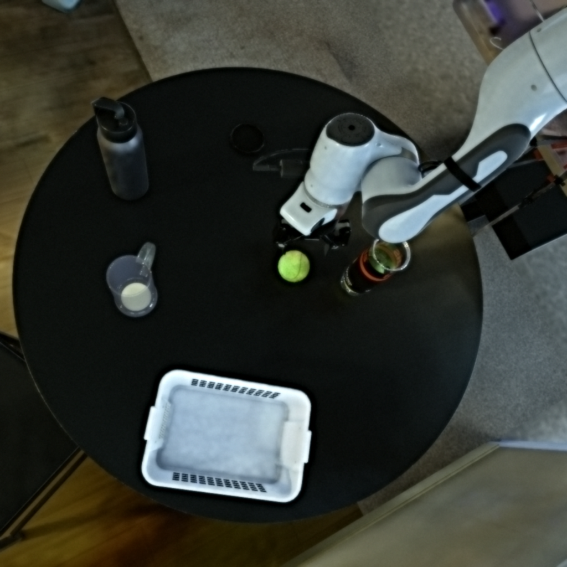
* **nearer item, point [355, 237] vs the white container located at [228, 420]:** The white container located at [228, 420].
* **camera depth of the black round lid located at [245, 133]:** 1.17 m.
* **3D distance between the clear mug located at [137, 276] and the grey water bottle located at [130, 164]:** 0.22 m.
* **the black round lid located at [245, 133] distance from the green ball located at [293, 259]:** 0.36 m.
* **the green ball located at [293, 259] camera depth:** 1.03 m.
